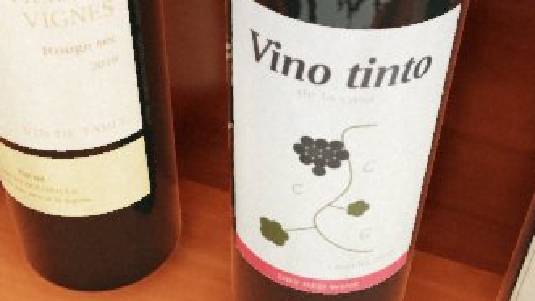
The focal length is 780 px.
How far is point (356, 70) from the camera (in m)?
0.22
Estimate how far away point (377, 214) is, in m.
0.27
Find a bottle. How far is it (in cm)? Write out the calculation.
Pixel: (312, 180)
Opposite edges: (228, 101), (445, 101)
Size in pixels = 445 - 228 = 217 px
Real size ~ 7.0 cm
Distance from the camera = focal length * real size / size in pixels = 780 * 7.0 / 217 = 25.2 cm
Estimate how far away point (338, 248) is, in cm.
27.2
